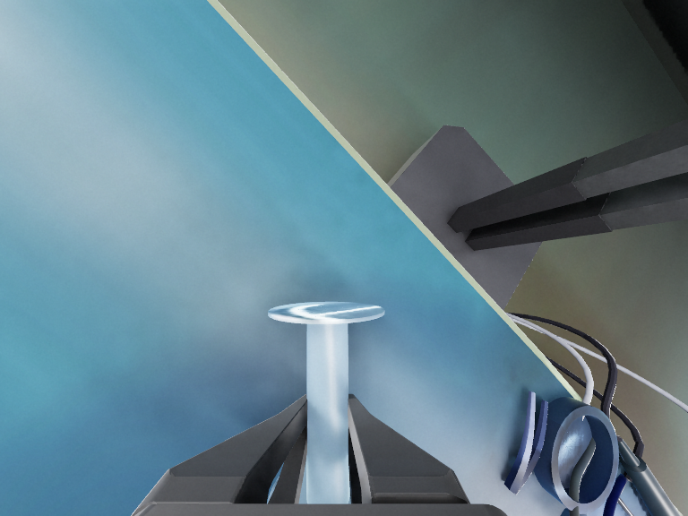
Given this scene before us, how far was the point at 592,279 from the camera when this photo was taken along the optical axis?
1324 millimetres

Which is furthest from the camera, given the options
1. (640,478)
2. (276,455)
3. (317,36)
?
(317,36)

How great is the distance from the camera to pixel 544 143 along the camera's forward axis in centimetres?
131.0

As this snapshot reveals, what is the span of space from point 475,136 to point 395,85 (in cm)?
49.0

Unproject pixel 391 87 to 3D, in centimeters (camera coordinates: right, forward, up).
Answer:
(22.2, 106.3, 80.6)

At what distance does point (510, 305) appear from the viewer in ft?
3.756

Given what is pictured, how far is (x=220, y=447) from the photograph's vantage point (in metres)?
0.059

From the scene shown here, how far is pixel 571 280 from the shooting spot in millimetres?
1276

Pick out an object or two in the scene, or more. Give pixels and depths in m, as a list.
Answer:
- soldering iron (651, 496): 0.193 m
- hollow ring (559, 465): 0.183 m

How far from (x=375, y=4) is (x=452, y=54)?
45.6 cm

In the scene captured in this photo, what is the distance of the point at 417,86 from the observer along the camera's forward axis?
1105mm

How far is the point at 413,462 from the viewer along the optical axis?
0.051m

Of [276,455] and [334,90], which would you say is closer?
[276,455]

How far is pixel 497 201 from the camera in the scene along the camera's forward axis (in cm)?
61.8

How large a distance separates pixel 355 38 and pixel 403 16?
1.057ft

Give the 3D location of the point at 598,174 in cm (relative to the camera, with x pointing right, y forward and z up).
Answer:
(46.4, 41.0, 15.2)

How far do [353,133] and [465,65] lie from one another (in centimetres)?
79.5

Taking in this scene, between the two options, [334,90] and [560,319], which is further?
[560,319]
